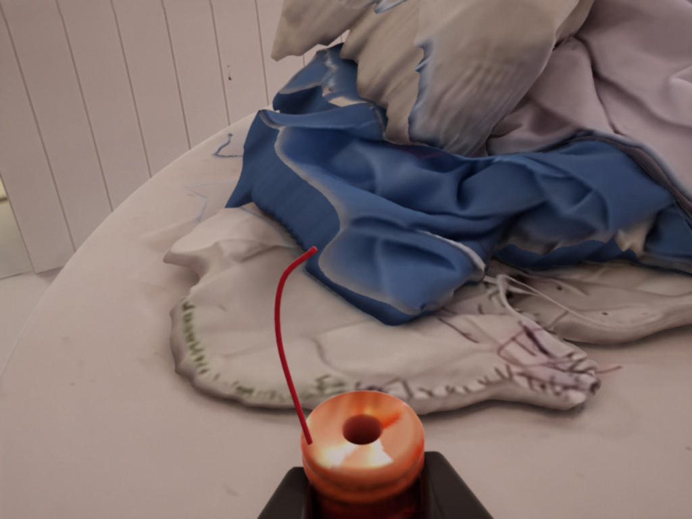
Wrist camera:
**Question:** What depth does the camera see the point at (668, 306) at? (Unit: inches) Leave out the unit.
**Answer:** 9.1

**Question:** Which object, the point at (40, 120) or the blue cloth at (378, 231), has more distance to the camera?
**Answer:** point at (40, 120)

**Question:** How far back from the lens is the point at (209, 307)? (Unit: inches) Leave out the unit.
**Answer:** 9.4

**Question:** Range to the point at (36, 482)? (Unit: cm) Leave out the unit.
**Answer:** 19.4

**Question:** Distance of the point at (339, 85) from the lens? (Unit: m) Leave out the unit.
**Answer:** 0.328

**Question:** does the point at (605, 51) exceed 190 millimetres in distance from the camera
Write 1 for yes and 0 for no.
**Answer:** 1

